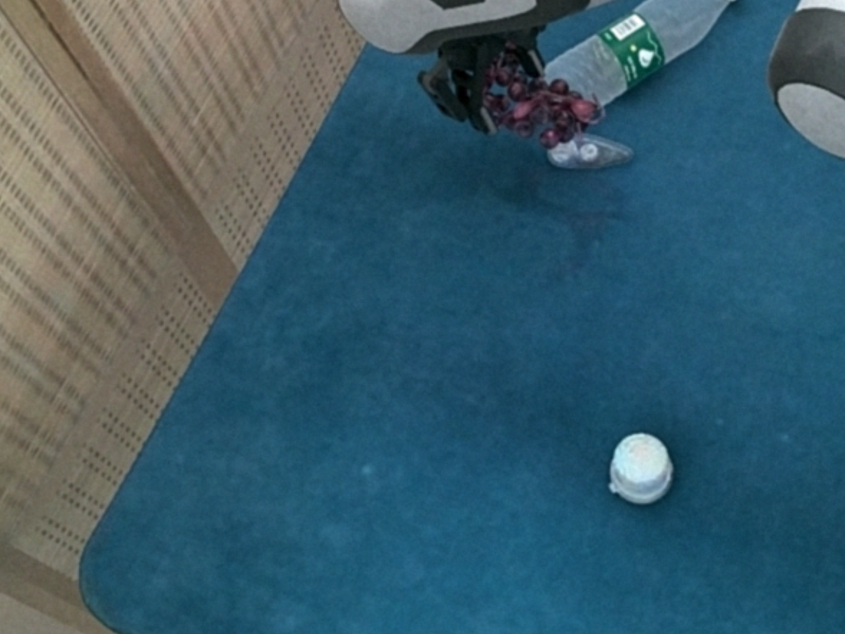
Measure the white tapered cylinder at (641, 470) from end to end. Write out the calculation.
Real size ≈ 5.9 cm
Edge pixels: (641, 434), (641, 498)
Size in pixels = 498 - 434 = 64 px
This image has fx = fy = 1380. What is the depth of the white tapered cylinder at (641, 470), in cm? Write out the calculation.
Distance = focal length · real size / size in pixels = 1380 · 5.9 / 64 = 127.2 cm
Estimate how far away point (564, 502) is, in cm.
125.4
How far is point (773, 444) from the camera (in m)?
1.247
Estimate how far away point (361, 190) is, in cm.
140.7
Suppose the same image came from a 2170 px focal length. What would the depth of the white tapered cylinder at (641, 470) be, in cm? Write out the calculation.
Distance = focal length · real size / size in pixels = 2170 · 5.9 / 64 = 200.0 cm
